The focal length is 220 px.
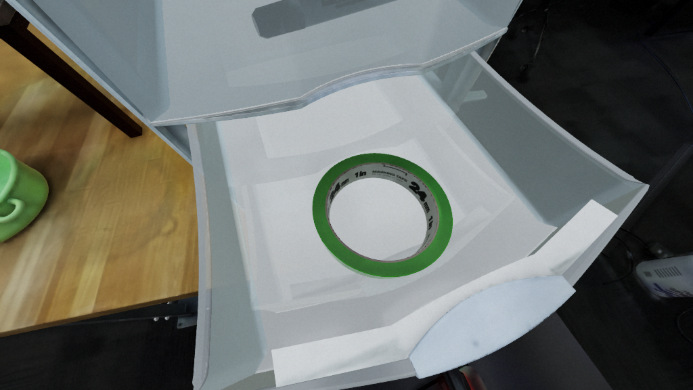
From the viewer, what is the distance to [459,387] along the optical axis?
8.58 inches

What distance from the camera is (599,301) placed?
3.071 feet

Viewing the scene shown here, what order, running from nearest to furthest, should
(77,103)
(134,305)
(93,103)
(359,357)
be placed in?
(359,357) → (134,305) → (93,103) → (77,103)

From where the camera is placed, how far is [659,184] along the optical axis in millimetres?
1183

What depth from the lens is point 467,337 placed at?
0.094 m

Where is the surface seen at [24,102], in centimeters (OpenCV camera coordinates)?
(-64.9, -18.6, 44.6)

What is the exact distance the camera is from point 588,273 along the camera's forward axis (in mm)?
985

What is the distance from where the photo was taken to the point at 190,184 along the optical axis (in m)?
0.365

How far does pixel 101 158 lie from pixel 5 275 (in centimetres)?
19.7

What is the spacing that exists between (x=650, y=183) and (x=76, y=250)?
2.201m

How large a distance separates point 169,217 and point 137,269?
3.08 inches

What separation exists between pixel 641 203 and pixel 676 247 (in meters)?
0.227

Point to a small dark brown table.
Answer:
(55,66)

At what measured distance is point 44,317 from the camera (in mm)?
281

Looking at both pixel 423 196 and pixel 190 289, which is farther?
pixel 190 289

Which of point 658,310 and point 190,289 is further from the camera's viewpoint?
point 658,310

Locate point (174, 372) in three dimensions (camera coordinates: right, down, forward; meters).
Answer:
(-0.643, 0.665, 0.828)

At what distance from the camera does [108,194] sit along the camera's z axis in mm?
357

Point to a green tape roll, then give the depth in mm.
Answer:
[380,161], 178 mm
